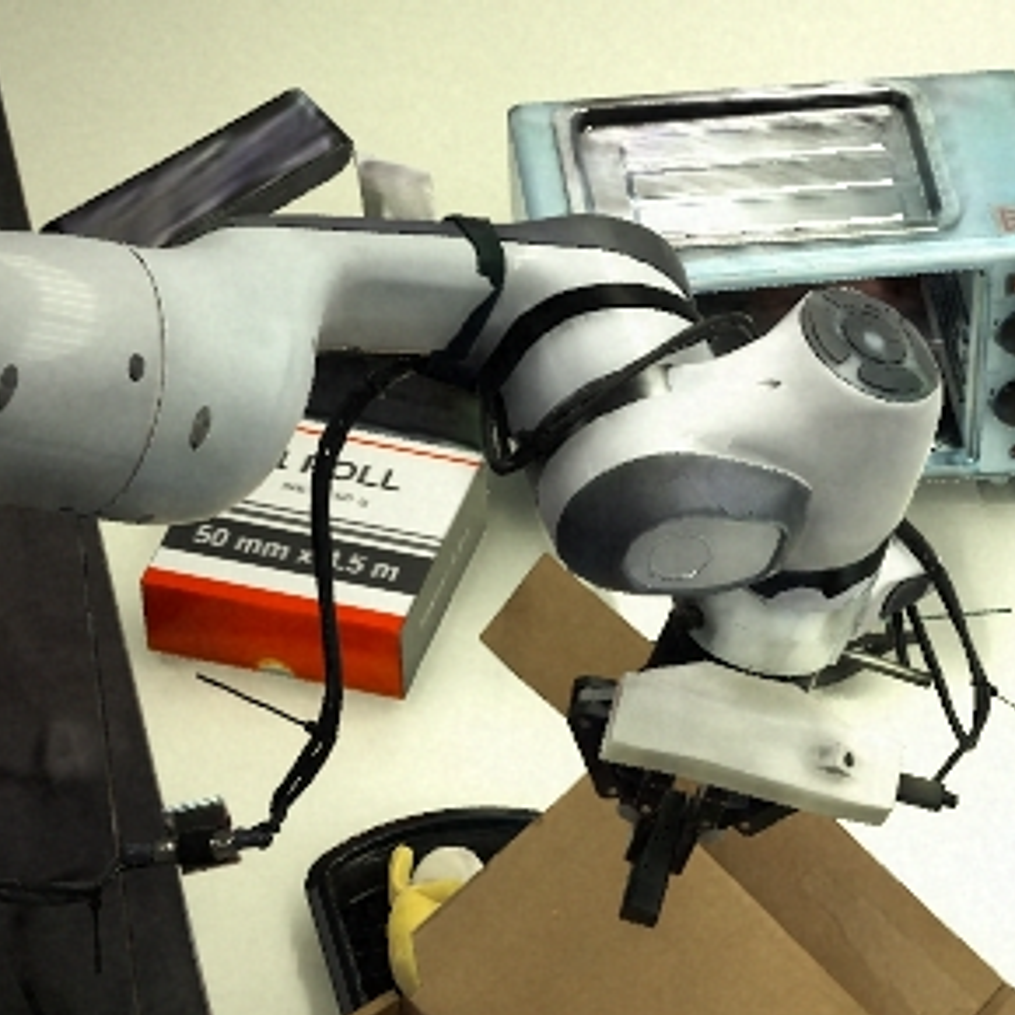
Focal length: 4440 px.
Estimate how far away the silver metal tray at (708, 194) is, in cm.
266.9
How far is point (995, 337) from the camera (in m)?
2.668
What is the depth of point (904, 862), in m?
2.543
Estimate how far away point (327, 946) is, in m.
2.428
